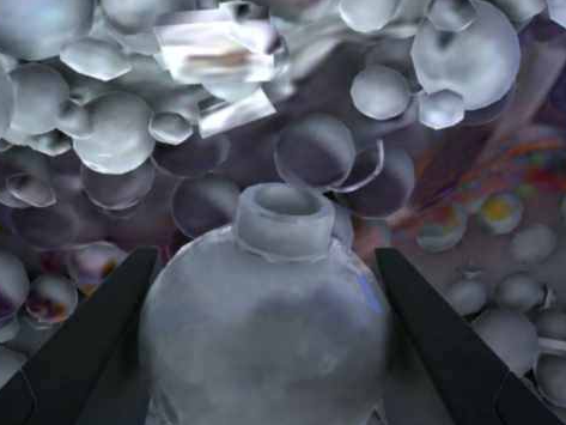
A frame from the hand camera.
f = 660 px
From where the picture was taken, the grey ball at (261, 328) is about 3.3 inches away.
The spot at pixel (83, 345) lies at roughly 3.5 inches from the camera.
Measured from the camera, the spot at pixel (195, 243) is 3.9 inches away.
Ranking the spot at pixel (283, 237) and the spot at pixel (30, 293) by depth, the farther comes out as the spot at pixel (30, 293).
